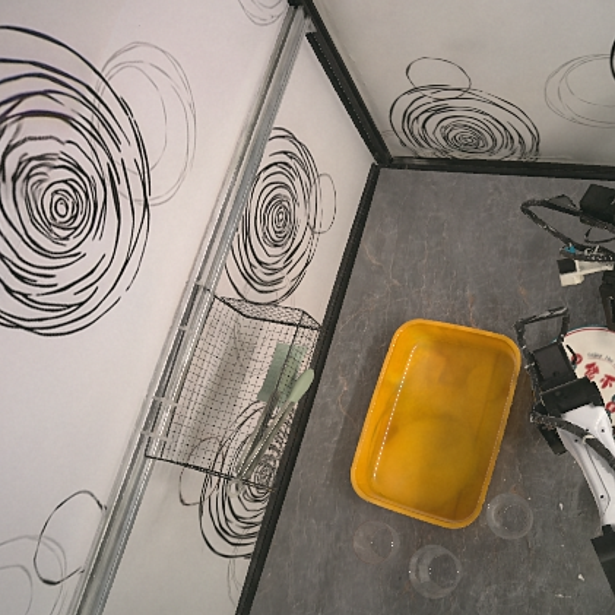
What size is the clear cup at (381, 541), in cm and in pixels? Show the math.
Real span ≈ 8.4 cm
Opposite edges: (352, 541), (399, 541)
Span in the image = 399 - 352 = 47 px
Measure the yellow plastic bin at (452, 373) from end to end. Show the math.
Real span ≈ 35.7 cm
Opposite edges: (408, 515), (464, 325)
Span in the image = √((464 - 408)² + (515 - 325)²) = 198 px
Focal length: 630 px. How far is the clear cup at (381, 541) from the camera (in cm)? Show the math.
Depth = focal length × real span / span in the image = 630 × 8.4 / 47 = 112.6 cm
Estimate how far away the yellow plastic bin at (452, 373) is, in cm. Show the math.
Depth = focal length × real span / span in the image = 630 × 35.7 / 198 = 113.6 cm
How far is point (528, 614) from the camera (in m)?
1.045
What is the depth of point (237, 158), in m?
0.996
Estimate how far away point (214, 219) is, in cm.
97.3
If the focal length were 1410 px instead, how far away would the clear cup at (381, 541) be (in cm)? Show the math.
Depth = focal length × real span / span in the image = 1410 × 8.4 / 47 = 252.0 cm
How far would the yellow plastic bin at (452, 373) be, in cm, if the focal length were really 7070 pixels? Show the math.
Depth = focal length × real span / span in the image = 7070 × 35.7 / 198 = 1274.7 cm
